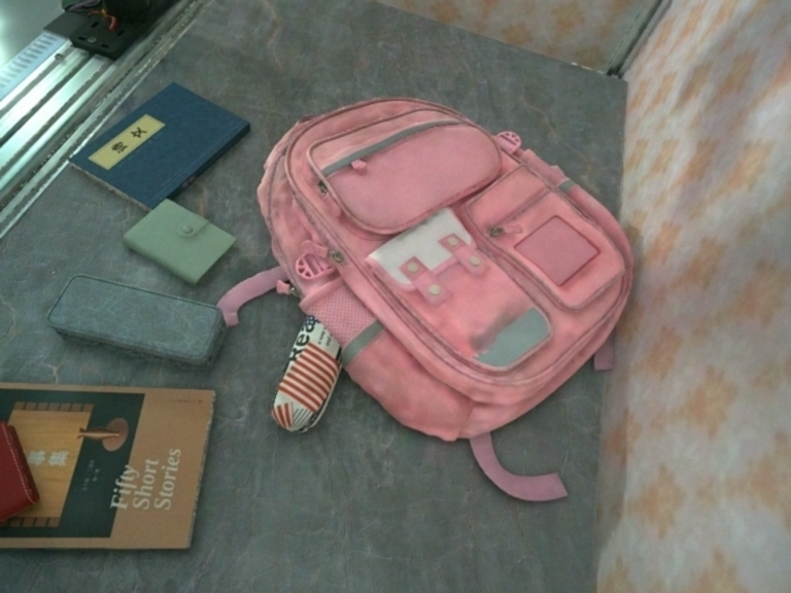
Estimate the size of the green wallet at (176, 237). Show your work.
Actual size: about 10.3 cm
Endpoints: (143, 218), (220, 264)
Size in pixels = sqrt((220 - 143)^2 + (264 - 218)^2) = 90 px
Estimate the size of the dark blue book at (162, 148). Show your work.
Actual size: about 18.6 cm
Endpoints: (107, 189), (220, 106)
Size in pixels = sqrt((220 - 107)^2 + (189 - 106)^2) = 140 px
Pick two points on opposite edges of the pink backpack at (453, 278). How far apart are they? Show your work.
Actual size: about 46.9 cm
Endpoints: (263, 166), (607, 370)
Size in pixels = sqrt((607 - 263)^2 + (370 - 166)^2) = 400 px
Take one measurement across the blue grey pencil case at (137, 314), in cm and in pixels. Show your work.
Actual size: about 6.9 cm
Endpoints: (128, 355), (144, 288)
Size in pixels = sqrt((144 - 128)^2 + (355 - 288)^2) = 69 px
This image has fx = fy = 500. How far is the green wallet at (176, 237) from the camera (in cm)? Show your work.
Depth = focal length * actual size / size in pixels = 500 * 10.3 / 90 = 57.2 cm
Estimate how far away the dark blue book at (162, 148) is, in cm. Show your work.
Depth = focal length * actual size / size in pixels = 500 * 18.6 / 140 = 66.4 cm
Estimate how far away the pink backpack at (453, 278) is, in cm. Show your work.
Depth = focal length * actual size / size in pixels = 500 * 46.9 / 400 = 58.6 cm
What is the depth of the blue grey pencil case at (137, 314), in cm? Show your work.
Depth = focal length * actual size / size in pixels = 500 * 6.9 / 69 = 50.0 cm
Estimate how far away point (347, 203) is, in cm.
52.9
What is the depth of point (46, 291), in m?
0.529
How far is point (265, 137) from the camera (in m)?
0.681
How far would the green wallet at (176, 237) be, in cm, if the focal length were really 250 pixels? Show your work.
Depth = focal length * actual size / size in pixels = 250 * 10.3 / 90 = 28.6 cm
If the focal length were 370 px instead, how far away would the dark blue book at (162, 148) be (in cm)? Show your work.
Depth = focal length * actual size / size in pixels = 370 * 18.6 / 140 = 49.2 cm
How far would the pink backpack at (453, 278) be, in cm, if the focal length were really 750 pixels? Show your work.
Depth = focal length * actual size / size in pixels = 750 * 46.9 / 400 = 87.9 cm
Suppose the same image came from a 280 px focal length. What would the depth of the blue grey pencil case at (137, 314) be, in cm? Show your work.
Depth = focal length * actual size / size in pixels = 280 * 6.9 / 69 = 28.0 cm
